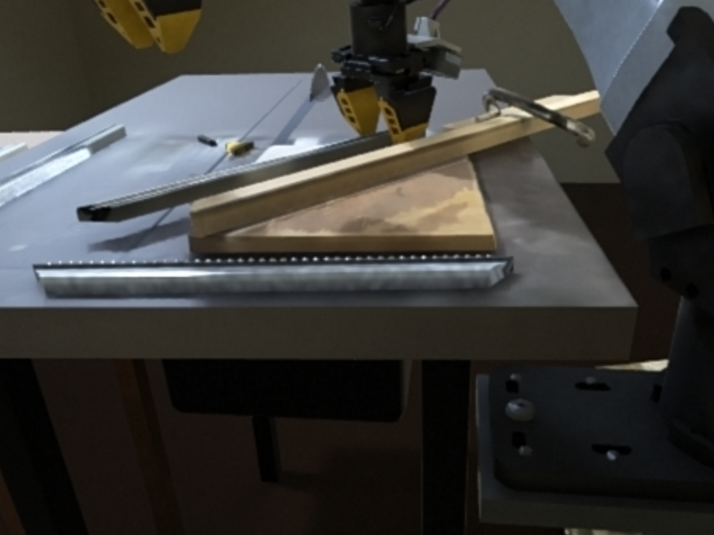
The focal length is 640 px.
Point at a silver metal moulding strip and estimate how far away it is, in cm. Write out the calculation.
Position in the image: (428, 271)
Edge pixels: (36, 278), (511, 271)
Apparent size = √((511 − 36)² + (278 − 271)²) = 475 px
Physical size ≈ 31.9 cm
Distance = focal length × physical size ÷ apparent size = 640 × 31.9 ÷ 475 = 43.0 cm
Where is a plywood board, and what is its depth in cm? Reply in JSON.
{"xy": [295, 215], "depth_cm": 51.1}
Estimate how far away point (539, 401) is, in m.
0.27
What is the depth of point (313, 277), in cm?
42.1
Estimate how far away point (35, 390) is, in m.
0.67
